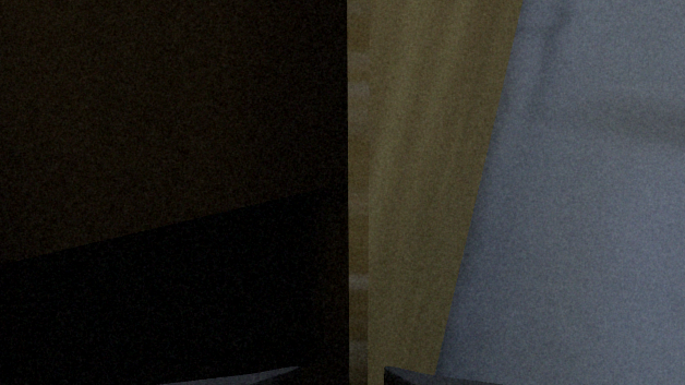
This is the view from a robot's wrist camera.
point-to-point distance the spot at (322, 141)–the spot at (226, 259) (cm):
6
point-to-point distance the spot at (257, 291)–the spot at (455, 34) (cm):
30
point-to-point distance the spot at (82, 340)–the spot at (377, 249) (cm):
29
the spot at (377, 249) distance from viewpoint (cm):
47
